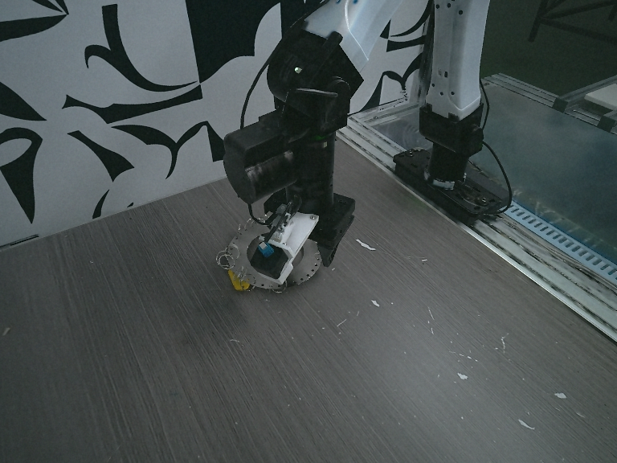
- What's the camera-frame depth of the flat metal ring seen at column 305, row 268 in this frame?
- Somewhere near 59.9 cm.
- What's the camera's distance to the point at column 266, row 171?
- I'd estimate 41.1 cm.
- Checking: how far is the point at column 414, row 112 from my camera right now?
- About 98.3 cm.
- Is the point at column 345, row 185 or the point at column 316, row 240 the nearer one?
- The point at column 316, row 240 is nearer.
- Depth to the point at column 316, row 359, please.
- I'd say 49.5 cm.
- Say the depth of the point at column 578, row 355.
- Looks like 50.1 cm.
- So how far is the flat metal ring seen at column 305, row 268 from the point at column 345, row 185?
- Close to 22.5 cm.
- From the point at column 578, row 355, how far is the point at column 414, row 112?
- Straight line: 65.1 cm.
